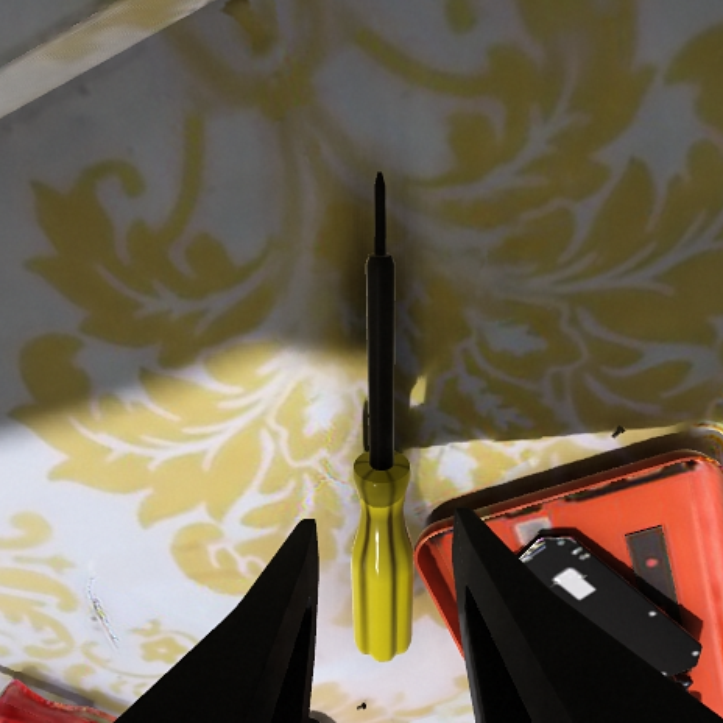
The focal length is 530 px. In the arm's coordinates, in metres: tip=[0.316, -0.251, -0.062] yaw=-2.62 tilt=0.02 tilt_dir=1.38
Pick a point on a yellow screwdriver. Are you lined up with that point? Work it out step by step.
Yellow screwdriver: pixel (380, 614)
Spot straight below the gripper: (383, 500)
Error right in the picture ≈ 0.000 m
Error up in the picture ≈ -0.034 m
Picture right, in the arm's axes = (cos(yaw), sin(yaw)) = (cos(-2.62), sin(-2.62)) = (-0.867, -0.498)
Picture up, in the arm's axes = (-sin(yaw), cos(yaw)) = (0.498, -0.867)
Move = error right * picture right + error up * picture up = 0.000 * (-0.867, -0.498) + (-0.034) * (0.498, -0.867) = (-0.017, 0.029) m
New position = tip + move = (0.316, -0.251) + (-0.017, 0.029) = (0.299, -0.222) m
Distance to move = sqrt((-0.017)^2 + 0.029^2) = 0.034 m
Lined up (within 0.02 m)? 0.034 >= 0.02, so no
